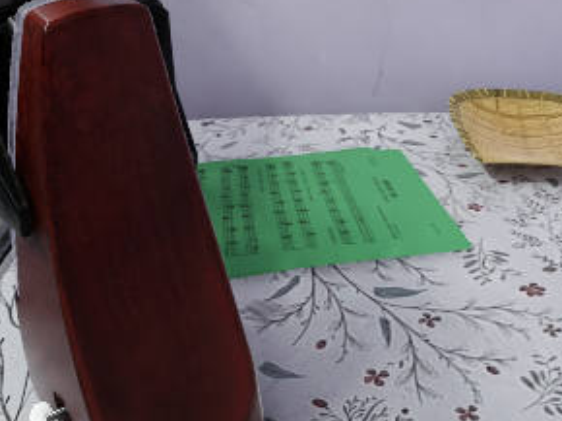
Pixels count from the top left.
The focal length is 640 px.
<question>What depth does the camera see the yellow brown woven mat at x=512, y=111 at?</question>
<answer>689 millimeters</answer>
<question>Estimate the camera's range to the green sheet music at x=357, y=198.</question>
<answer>529 millimeters</answer>
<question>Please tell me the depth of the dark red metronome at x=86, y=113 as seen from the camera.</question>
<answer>201 millimeters</answer>
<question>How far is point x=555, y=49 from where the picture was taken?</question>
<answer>775 millimeters</answer>
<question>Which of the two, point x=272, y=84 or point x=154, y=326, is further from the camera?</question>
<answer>point x=272, y=84</answer>
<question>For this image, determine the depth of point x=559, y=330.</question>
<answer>353 millimeters</answer>
